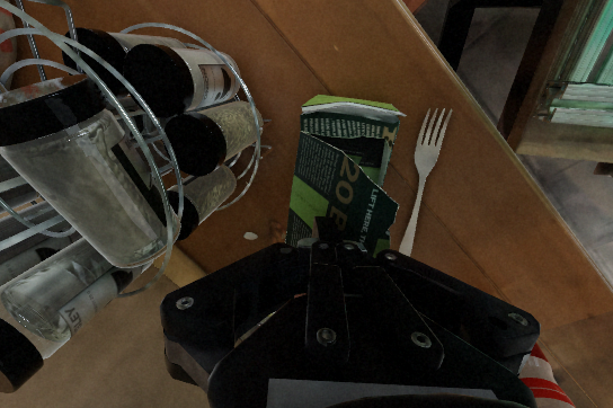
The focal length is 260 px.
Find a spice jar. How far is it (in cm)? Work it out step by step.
Pixel: (116, 191)
Edge pixels: (56, 133), (143, 264)
Apparent span = √((143 - 56)² + (264 - 133)²) = 157 px
Actual span ≈ 7.3 cm
Depth = focal length × actual span / apparent span = 260 × 7.3 / 157 = 12.1 cm
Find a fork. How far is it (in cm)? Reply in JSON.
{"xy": [422, 159], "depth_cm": 25.4}
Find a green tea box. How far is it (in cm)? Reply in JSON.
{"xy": [319, 173], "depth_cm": 17.7}
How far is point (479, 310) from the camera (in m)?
0.091
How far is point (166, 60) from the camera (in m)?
0.164
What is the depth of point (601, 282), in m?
0.266
